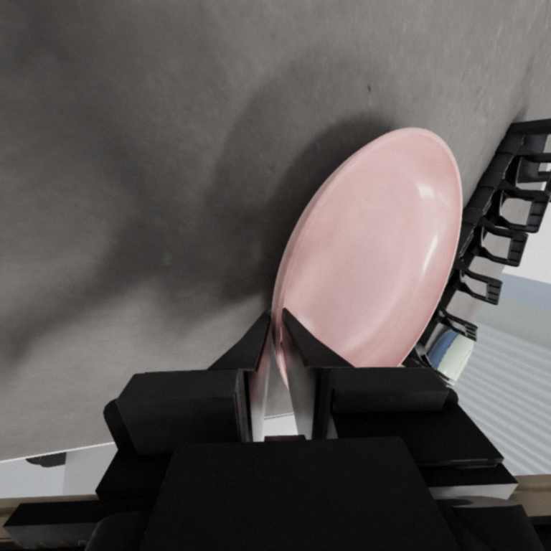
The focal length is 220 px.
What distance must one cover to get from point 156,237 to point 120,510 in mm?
85

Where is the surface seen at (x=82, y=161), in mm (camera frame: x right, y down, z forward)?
(-65, -39, 74)

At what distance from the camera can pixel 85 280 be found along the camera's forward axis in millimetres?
85

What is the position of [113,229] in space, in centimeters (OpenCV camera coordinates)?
(-6.3, -1.8, 8.6)

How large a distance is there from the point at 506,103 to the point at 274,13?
0.388 m

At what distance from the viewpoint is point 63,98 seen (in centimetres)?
6.7

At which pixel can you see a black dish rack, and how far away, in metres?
(518, 152), 0.318 metres

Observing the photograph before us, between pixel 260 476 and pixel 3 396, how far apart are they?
0.379ft

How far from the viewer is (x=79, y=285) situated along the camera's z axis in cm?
8.5

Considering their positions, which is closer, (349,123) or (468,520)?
(468,520)

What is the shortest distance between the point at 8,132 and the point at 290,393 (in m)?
0.130

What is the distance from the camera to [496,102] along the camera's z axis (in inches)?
10.80

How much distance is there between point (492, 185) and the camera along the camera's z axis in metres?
0.319

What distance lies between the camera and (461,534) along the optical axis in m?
0.027

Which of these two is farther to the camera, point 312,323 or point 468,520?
point 312,323

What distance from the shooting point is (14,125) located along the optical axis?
6.4 cm

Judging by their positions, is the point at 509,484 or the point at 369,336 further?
the point at 369,336

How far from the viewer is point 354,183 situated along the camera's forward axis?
137 millimetres
